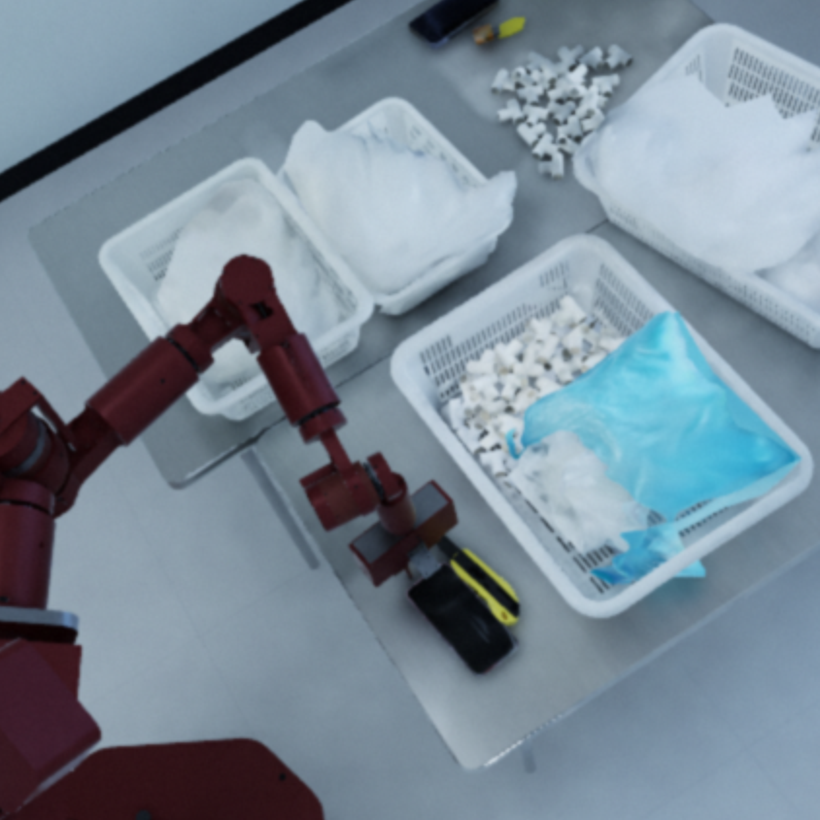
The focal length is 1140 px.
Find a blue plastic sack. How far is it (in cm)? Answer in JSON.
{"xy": [681, 403], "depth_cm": 142.1}
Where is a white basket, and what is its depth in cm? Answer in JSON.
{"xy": [422, 387], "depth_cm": 166.1}
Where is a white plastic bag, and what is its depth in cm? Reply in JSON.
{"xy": [414, 206], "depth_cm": 169.3}
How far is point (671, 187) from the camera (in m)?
1.589
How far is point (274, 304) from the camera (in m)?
1.358
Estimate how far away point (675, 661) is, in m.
2.250
